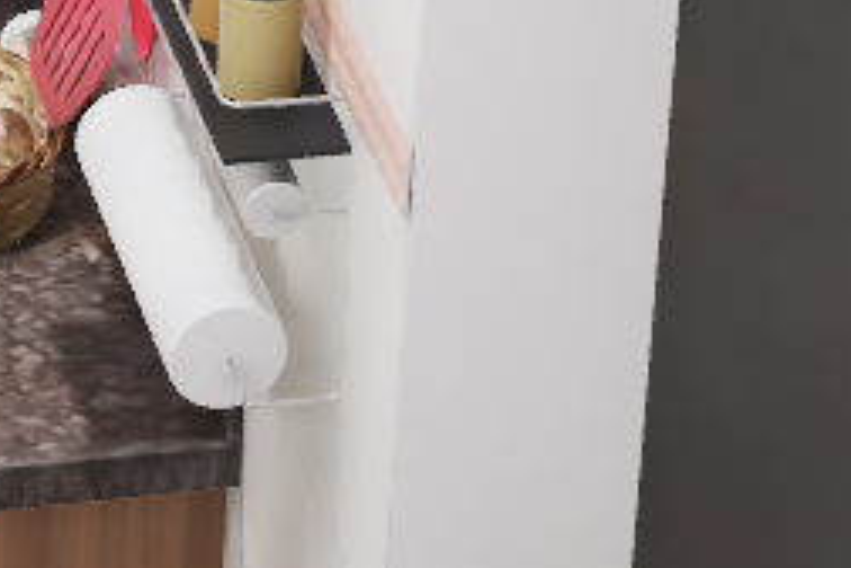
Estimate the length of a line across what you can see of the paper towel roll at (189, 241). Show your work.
True size ≈ 6.3 cm
Edges: (125, 270), (236, 222)
Size in the image = √((236 − 125)² + (270 − 222)²) = 121 px
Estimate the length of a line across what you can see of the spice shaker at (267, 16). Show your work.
True size ≈ 4.2 cm
Edges: (219, 15), (303, 18)
Size in the image = √((303 − 219)² + (18 − 15)²) = 84 px
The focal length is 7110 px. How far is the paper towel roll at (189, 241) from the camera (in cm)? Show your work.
Distance = focal length × true size / size in the image = 7110 × 6.3 / 121 = 370.2 cm
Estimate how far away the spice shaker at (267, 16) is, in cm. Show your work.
Distance = focal length × true size / size in the image = 7110 × 4.2 / 84 = 355.5 cm
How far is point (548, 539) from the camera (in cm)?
359.1
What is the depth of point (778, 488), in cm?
478.7
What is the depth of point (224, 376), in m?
3.675
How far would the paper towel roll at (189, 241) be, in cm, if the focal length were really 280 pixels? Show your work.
Distance = focal length × true size / size in the image = 280 × 6.3 / 121 = 14.6 cm
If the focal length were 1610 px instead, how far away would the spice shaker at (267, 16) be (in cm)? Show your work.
Distance = focal length × true size / size in the image = 1610 × 4.2 / 84 = 80.5 cm
